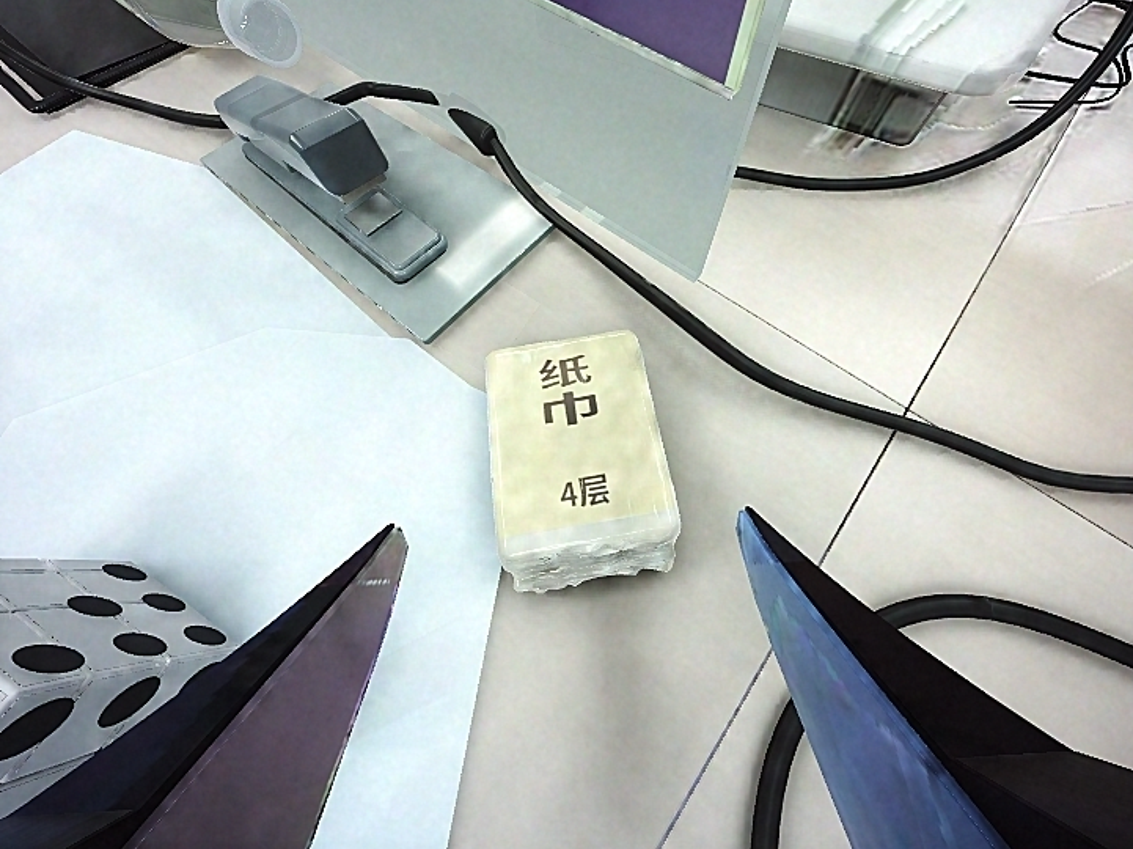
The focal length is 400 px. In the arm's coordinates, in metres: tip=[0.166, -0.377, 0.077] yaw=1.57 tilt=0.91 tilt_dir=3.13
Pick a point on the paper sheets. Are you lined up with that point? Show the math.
Paper sheets: at (201, 264)
Spot straight below the gripper: (579, 543)
Error right in the image ≈ -0.181 m
Error up in the image ≈ 0.139 m
Image right, in the arm's axes = (cos(yaw), sin(yaw)) = (cos(1.57), sin(1.57)) = (0.001, 1.000)
Image up, in the arm's axes = (-sin(yaw), cos(yaw)) = (-1.000, 0.001)
Move = error right × image right + error up × image up = -0.181 × (0.001, 1.000) + 0.139 × (-1.000, 0.001) = (-0.139, -0.181) m
Target = tip + move = (0.166, -0.377) + (-0.139, -0.181) = (0.027, -0.558) m
Length of the move = √((-0.139)² + (-0.181)²) = 0.228 m
Lined up (within 0.02 m)? 0.228 ≥ 0.02, so no
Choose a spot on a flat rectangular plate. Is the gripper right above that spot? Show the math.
Flat rectangular plate: at (502, 238)
Spot straight below the gripper: (579, 543)
Error right in the image ≈ -0.035 m
Error up in the image ≈ 0.144 m
Image right, in the arm's axes = (cos(yaw), sin(yaw)) = (cos(1.57), sin(1.57)) = (0.001, 1.000)
Image up, in the arm's axes = (-sin(yaw), cos(yaw)) = (-1.000, 0.001)
Move = error right × image right + error up × image up = -0.035 × (0.001, 1.000) + 0.144 × (-1.000, 0.001) = (-0.144, -0.035) m
Target = tip + move = (0.166, -0.377) + (-0.144, -0.035) = (0.022, -0.412) m
Length of the move = √((-0.144)² + (-0.035)²) = 0.148 m
Lined up (within 0.02 m)? 0.148 ≥ 0.02, so no
